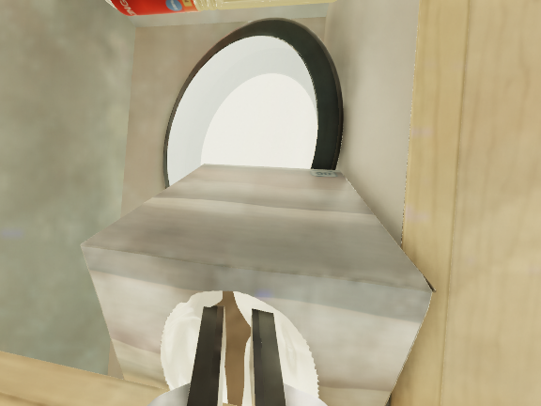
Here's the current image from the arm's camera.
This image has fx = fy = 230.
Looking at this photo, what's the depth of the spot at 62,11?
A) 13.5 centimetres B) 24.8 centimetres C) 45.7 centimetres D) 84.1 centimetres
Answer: B)
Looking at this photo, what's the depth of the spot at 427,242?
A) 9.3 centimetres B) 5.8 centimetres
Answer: A)
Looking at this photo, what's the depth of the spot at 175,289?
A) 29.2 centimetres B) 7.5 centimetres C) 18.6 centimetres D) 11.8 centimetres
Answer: B)
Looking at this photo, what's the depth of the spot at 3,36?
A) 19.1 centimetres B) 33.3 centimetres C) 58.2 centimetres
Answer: A)
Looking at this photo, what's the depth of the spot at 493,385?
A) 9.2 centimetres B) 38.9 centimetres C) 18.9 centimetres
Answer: A)
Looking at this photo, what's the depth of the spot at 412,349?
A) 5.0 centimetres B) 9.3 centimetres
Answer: B)
